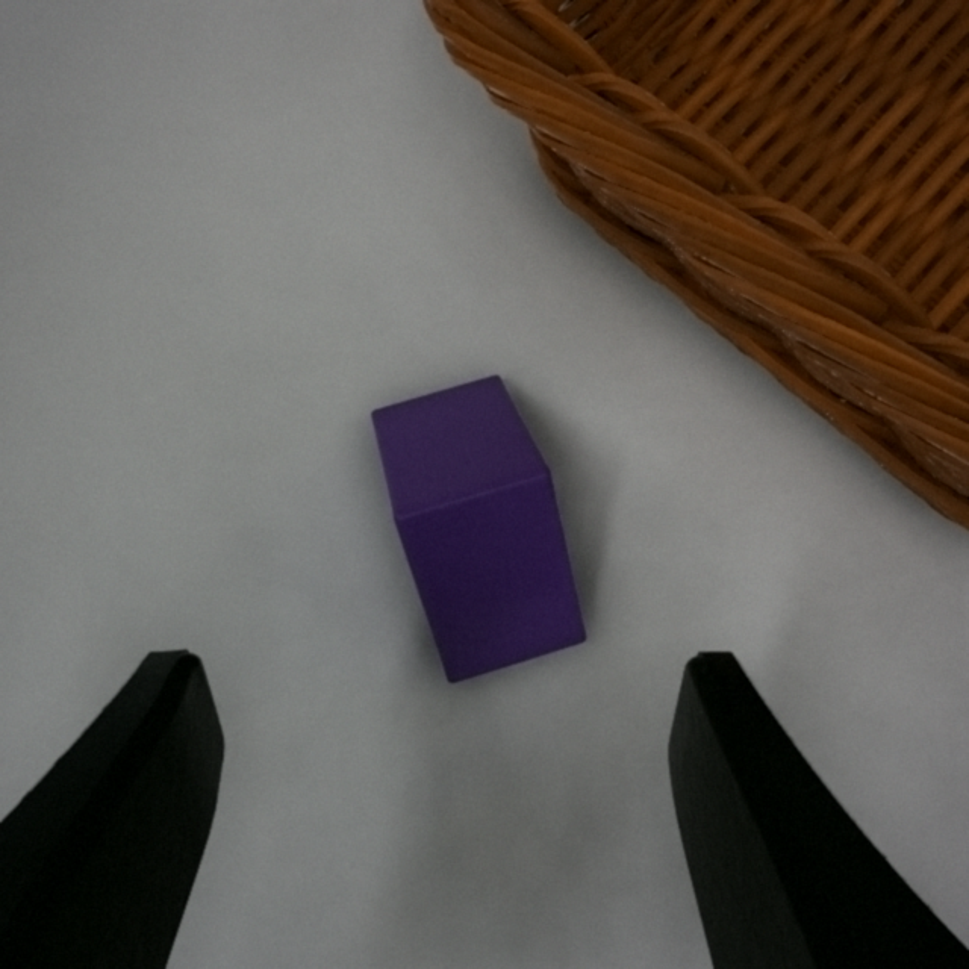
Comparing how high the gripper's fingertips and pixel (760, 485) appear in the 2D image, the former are lower.
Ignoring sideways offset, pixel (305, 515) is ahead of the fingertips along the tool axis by 5.9 cm.
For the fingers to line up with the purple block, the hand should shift 0.9 cm right.
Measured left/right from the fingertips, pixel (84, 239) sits 8.5 cm left.
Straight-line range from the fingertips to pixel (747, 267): 7.1 cm.
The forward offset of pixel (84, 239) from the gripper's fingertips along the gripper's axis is 10.7 cm.
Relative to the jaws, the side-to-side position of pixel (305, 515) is 3.2 cm left.
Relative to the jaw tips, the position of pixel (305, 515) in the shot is higher.
